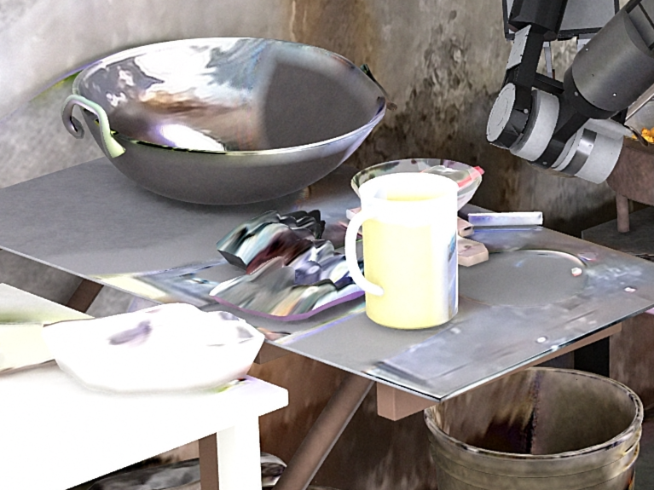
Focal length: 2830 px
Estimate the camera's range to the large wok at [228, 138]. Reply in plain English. Roughly 12.7 feet.
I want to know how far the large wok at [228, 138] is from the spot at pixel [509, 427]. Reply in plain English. I'd say 2.2 feet.
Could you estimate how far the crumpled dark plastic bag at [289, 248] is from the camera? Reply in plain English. The depth is 11.3 feet.
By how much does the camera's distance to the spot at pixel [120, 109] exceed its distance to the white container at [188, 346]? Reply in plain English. That's about 2.0 feet.
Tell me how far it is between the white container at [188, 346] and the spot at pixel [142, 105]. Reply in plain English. It's about 2.3 feet.
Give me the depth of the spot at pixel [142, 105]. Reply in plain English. It's about 12.6 feet away.
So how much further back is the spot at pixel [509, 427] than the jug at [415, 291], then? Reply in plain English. About 3.0 feet further away.
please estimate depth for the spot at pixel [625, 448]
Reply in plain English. Roughly 13.0 feet.
